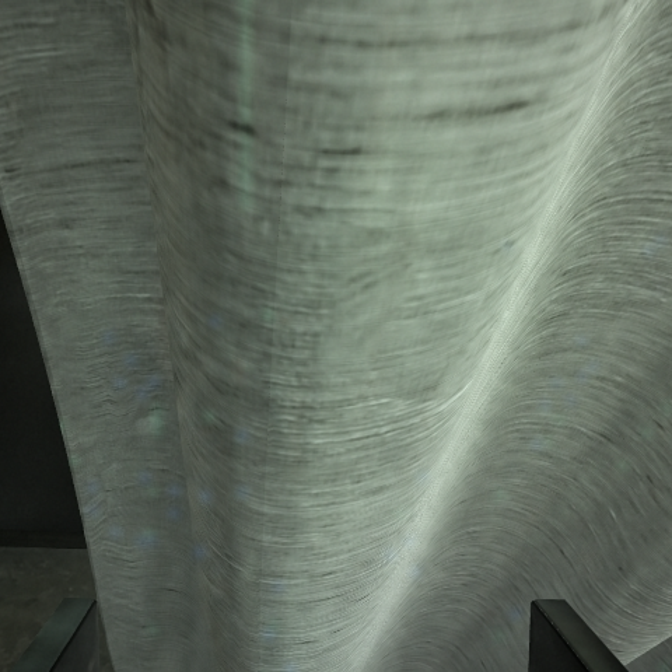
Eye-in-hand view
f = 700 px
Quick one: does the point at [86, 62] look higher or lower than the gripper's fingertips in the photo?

higher

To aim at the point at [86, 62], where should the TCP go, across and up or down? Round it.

left by 6 centimetres and up by 13 centimetres

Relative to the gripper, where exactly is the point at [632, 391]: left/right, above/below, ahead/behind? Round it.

right by 14 centimetres, up by 3 centimetres and forward by 14 centimetres

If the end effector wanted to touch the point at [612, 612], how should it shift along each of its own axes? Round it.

right by 17 centimetres, down by 10 centimetres and forward by 21 centimetres

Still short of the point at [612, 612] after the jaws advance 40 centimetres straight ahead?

no

